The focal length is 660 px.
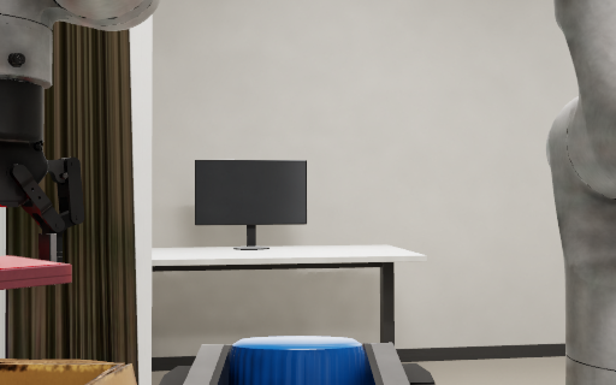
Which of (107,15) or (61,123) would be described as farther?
(61,123)

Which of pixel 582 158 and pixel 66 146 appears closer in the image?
pixel 582 158

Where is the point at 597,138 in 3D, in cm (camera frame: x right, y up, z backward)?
(22.5, 4.2, -51.2)

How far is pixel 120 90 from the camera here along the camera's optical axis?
6.059 ft

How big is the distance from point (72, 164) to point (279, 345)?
1.615 ft

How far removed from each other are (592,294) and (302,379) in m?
0.49

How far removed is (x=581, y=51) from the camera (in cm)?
54.3

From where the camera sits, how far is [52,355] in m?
1.57

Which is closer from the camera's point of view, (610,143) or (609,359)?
(610,143)

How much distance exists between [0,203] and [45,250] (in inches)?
2.26

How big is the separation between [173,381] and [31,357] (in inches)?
60.52

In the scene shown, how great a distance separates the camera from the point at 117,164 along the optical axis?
1.83 metres

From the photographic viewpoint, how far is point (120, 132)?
1844mm

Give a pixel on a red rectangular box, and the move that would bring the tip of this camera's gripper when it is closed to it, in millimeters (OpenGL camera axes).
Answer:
[31, 270], offset (-210, -14, -360)

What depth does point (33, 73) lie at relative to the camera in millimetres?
528

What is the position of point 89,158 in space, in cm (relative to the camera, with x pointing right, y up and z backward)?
(-56.7, 8.9, -171.2)

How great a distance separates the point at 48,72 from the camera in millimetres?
548

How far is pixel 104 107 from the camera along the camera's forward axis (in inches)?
69.82
